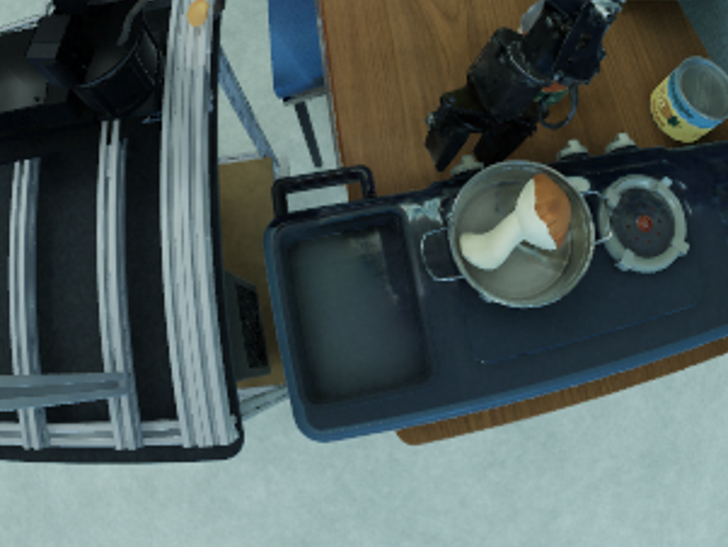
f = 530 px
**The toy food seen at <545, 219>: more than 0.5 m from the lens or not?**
No.

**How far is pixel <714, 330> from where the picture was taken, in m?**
Roughly 0.361 m.

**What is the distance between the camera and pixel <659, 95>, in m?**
Roughly 0.417 m.

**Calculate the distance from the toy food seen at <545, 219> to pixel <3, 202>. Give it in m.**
Roughly 0.535 m.

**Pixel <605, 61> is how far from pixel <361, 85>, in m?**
Roughly 0.239 m.

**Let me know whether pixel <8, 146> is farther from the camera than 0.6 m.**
No.

